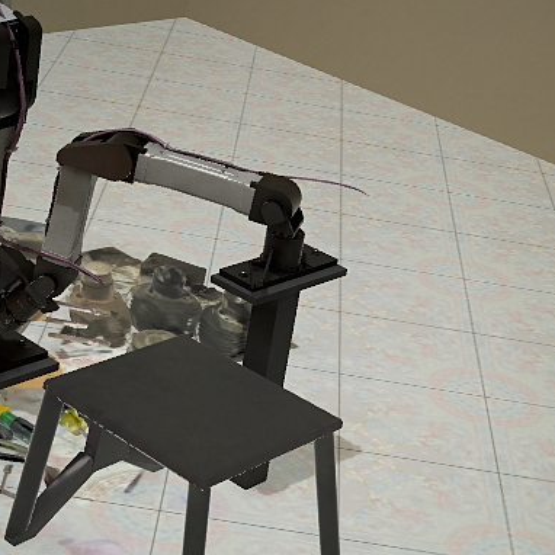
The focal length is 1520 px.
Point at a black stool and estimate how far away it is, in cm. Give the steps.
Location: (185, 407)
Edges: (32, 436), (335, 452)
Size in the image = sqrt((335 - 32)^2 + (452 - 436)^2) = 303 px
Actual size: about 44.6 cm
Distance from the camera = focal length * actual size / size in the image = 1520 * 44.6 / 303 = 223.7 cm
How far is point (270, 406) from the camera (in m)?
2.241
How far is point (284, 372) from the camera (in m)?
2.509
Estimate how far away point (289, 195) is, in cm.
237.0
